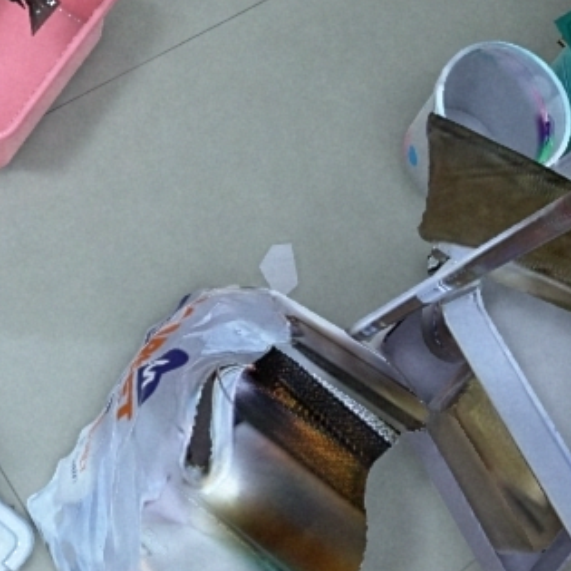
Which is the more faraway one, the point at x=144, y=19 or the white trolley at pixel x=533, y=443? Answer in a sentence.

From the camera's viewpoint, the farther of the point at x=144, y=19 and the white trolley at pixel x=533, y=443 is the point at x=144, y=19.

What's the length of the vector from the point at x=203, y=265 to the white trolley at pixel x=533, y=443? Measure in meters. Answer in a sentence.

The white trolley at pixel x=533, y=443 lies at a distance from the point at x=203, y=265 of about 0.54 m.

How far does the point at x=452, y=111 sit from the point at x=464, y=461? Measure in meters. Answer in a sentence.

The segment joining the point at x=464, y=461 and the point at x=452, y=111 has a length of 0.54 m.

